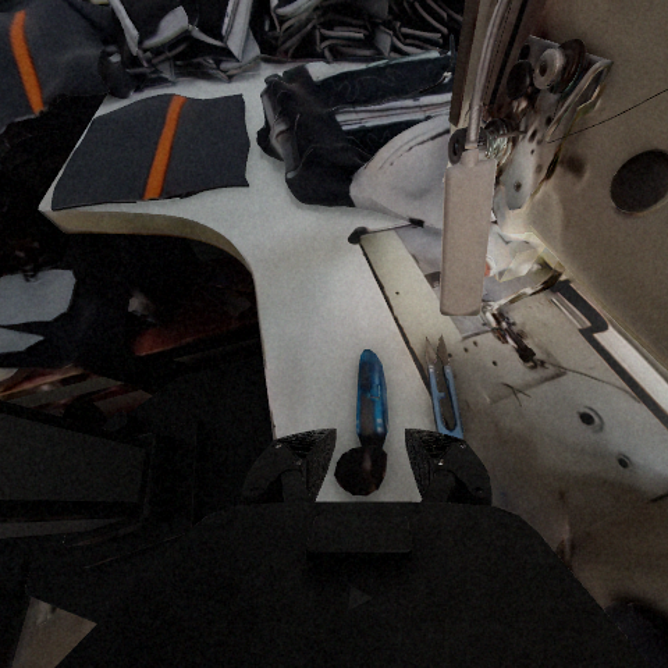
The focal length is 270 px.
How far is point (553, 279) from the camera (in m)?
0.236
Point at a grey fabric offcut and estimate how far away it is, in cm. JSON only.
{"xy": [42, 294], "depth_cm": 78.5}
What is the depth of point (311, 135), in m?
0.399
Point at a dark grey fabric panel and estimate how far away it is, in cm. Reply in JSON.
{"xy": [185, 159], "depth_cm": 47.2}
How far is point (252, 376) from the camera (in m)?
0.801
